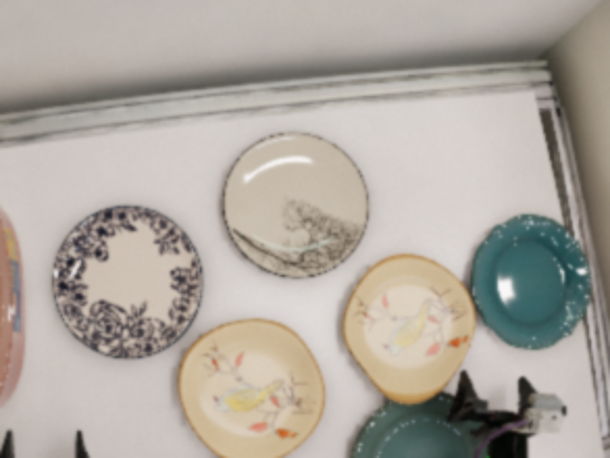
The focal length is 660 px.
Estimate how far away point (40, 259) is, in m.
0.881
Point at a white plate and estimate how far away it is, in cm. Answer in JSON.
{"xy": [107, 273], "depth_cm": 89.1}
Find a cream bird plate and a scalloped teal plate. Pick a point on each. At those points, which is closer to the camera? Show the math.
Cream bird plate: pixel (240, 415), depth ≈ 88.1 cm
Scalloped teal plate: pixel (519, 296), depth ≈ 101.2 cm
Comparison: 88.1 < 101.2
Answer: cream bird plate
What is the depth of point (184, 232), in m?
0.913
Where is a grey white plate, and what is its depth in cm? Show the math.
Location: (292, 196)
Edges: (223, 206), (368, 206)
Apparent size = 368 − 223 = 145 px
Real size ≈ 21.3 cm
Depth = focal length × real size ÷ apparent size = 660 × 21.3 ÷ 145 = 97.0 cm
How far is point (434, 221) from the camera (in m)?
1.018
